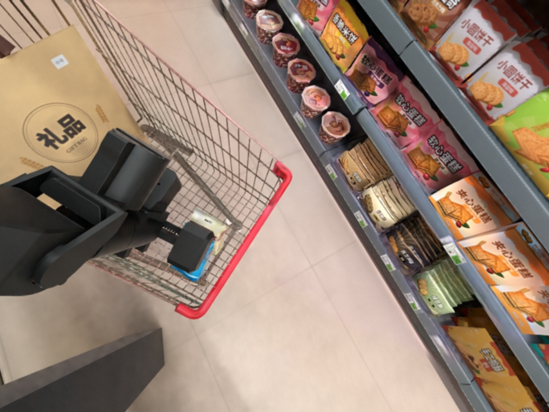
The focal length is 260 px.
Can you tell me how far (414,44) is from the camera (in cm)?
75.9

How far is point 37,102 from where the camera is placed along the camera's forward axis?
58.0cm

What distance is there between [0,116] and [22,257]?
1.936 feet

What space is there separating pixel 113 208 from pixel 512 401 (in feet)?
4.794

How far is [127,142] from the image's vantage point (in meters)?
0.224

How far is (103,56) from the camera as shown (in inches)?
28.37

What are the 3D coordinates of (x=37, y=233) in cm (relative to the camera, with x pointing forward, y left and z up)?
(16.5, 14.6, -1.7)

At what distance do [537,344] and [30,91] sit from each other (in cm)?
155.9

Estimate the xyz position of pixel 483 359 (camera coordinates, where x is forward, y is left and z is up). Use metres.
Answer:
(0.977, -0.813, -0.596)

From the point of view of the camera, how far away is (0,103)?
0.540 m

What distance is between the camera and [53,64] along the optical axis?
23.11 inches

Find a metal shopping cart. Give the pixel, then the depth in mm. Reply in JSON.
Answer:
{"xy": [237, 225], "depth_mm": 1138}

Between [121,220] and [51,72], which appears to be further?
[51,72]

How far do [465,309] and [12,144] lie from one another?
5.367ft

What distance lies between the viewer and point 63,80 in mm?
605

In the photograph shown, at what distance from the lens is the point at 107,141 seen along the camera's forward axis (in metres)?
0.223

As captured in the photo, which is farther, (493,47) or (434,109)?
(434,109)

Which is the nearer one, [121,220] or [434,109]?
[121,220]
